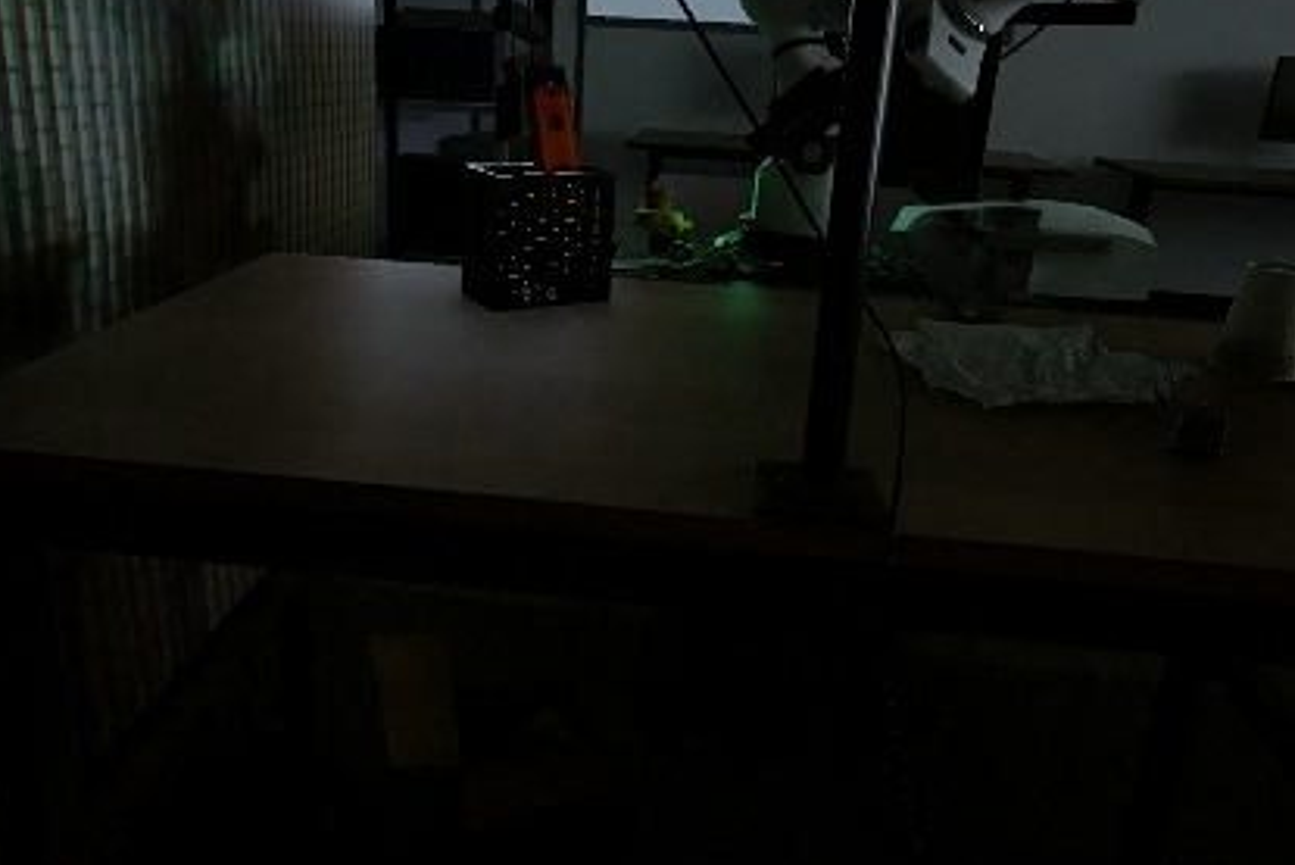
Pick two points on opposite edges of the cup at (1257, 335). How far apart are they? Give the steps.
True size ≈ 10.4 cm
Edge pixels: (1253, 377), (1267, 262)
Apparent size = √((1267 − 1253)² + (377 − 262)²) = 116 px
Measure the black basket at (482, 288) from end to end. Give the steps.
True size ≈ 15.5 cm
Edge pixels: (462, 237), (611, 237)
Apparent size = 611 − 462 = 149 px
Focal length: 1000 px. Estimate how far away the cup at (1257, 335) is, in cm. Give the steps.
Depth = focal length × true size ÷ apparent size = 1000 × 10.4 ÷ 116 = 89.7 cm
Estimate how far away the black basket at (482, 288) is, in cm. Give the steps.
Depth = focal length × true size ÷ apparent size = 1000 × 15.5 ÷ 149 = 104.0 cm
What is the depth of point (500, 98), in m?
1.44
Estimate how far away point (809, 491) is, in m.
0.60
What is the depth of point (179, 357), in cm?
81.5
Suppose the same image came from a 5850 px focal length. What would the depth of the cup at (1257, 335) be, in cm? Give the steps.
Depth = focal length × true size ÷ apparent size = 5850 × 10.4 ÷ 116 = 524.5 cm
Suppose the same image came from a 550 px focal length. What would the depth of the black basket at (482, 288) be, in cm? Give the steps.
Depth = focal length × true size ÷ apparent size = 550 × 15.5 ÷ 149 = 57.2 cm
